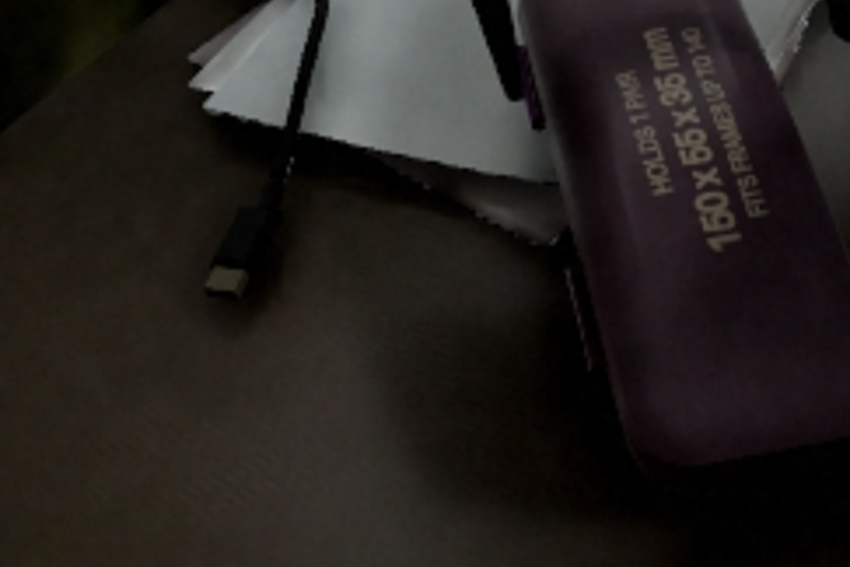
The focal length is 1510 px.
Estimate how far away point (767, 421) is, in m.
0.259
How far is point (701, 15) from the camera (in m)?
0.321
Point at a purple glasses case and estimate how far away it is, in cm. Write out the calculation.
Position in the image: (764, 323)
Edges: (580, 259), (811, 167)
Size in the image = √((811 − 580)² + (259 − 167)²) = 249 px
Real size ≈ 4.7 cm
Distance = focal length × real size ÷ size in the image = 1510 × 4.7 ÷ 249 = 28.5 cm
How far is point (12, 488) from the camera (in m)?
0.317
